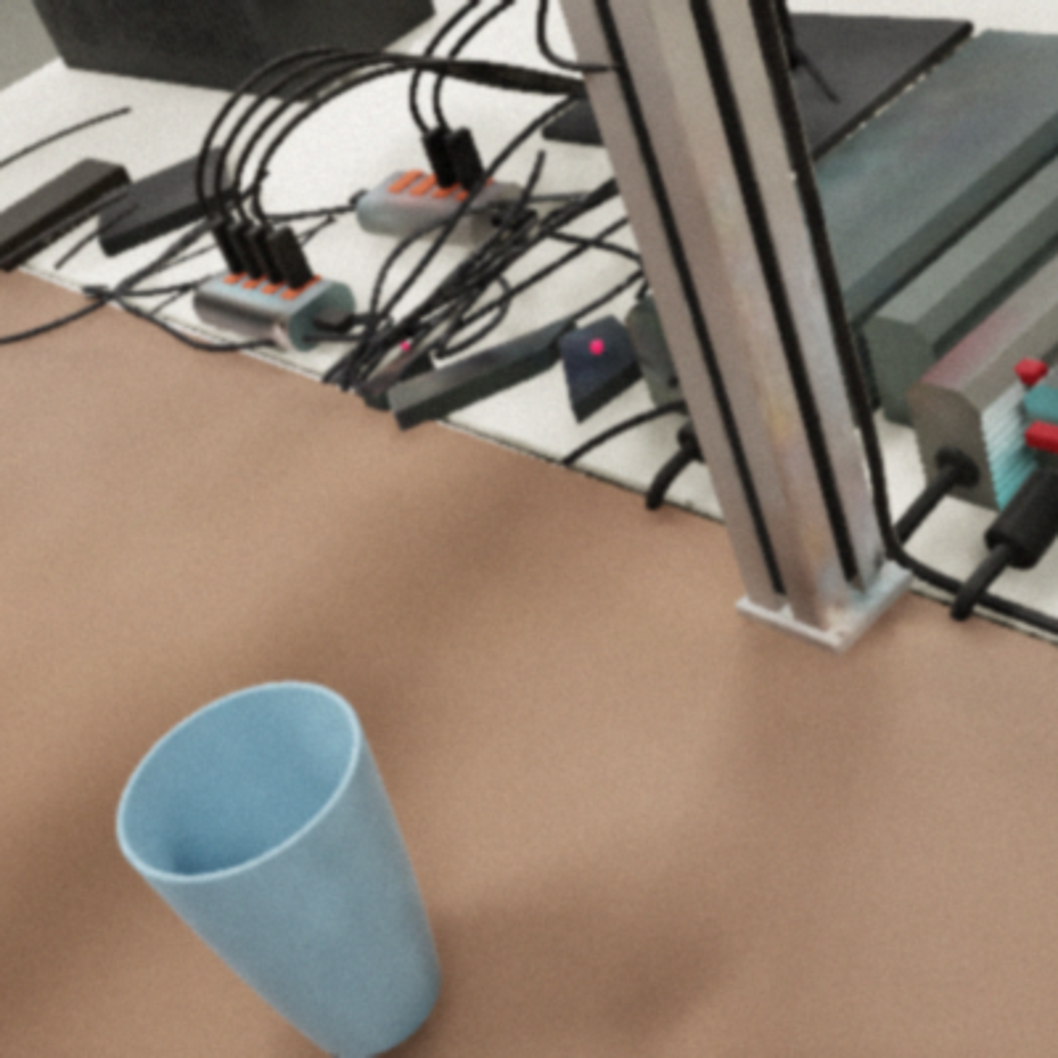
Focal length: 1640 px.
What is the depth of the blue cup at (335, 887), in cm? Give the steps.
True size ≈ 12.4 cm
Opposite edges: (181, 722), (437, 996)
Size in the image = √((437 - 181)² + (996 - 722)²) = 375 px
Depth = focal length · true size / size in the image = 1640 · 12.4 / 375 = 54.2 cm
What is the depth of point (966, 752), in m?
0.56
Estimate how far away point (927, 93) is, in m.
0.82
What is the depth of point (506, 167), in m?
1.06
